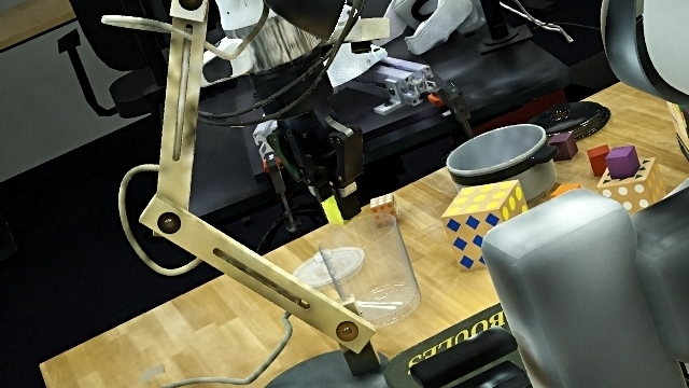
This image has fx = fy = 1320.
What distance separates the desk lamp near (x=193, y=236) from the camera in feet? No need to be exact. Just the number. 4
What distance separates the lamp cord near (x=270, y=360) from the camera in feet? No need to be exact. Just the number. 4
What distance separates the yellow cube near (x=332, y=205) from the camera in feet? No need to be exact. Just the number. 4
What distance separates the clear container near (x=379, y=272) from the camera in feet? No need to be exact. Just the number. 4
